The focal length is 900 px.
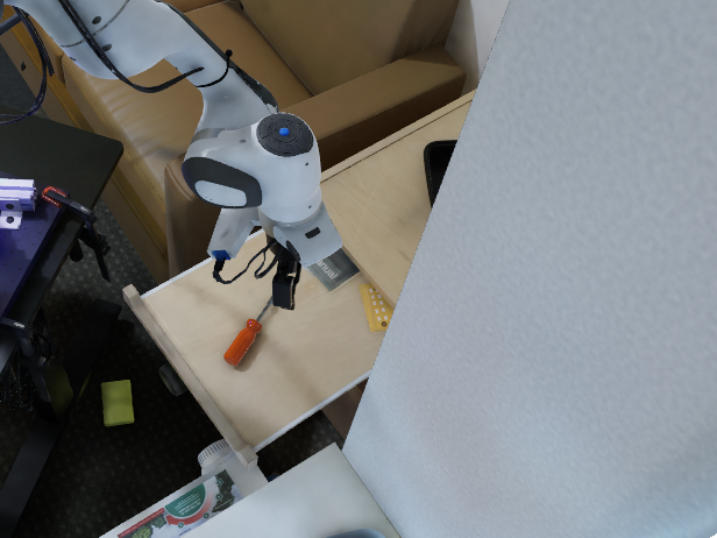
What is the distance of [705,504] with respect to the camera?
68.8 centimetres

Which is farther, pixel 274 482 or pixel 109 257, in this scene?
pixel 109 257

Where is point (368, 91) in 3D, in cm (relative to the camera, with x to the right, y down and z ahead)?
(2.1, -37.3, 189.4)

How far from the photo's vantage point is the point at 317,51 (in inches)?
83.63

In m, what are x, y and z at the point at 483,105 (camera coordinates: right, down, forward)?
(0.097, -0.126, 0.697)

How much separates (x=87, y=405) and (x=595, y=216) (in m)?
1.780

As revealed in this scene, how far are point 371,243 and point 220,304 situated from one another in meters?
0.297

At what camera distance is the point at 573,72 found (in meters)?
0.600

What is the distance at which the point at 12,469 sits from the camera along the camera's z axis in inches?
78.62

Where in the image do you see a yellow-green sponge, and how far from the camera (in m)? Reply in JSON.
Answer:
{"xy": [113, 393], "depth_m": 2.180}

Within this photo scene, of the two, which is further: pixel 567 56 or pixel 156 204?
pixel 156 204

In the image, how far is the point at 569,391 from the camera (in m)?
0.777

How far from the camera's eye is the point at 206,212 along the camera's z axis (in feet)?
5.797

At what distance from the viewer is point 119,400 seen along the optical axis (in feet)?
7.130

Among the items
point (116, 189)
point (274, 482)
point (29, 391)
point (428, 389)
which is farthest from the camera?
point (116, 189)

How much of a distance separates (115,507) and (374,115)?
1.067 m

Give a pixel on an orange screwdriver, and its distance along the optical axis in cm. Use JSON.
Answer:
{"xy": [238, 345], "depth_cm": 151.7}

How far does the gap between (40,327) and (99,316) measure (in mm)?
466

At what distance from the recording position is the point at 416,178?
174.2cm
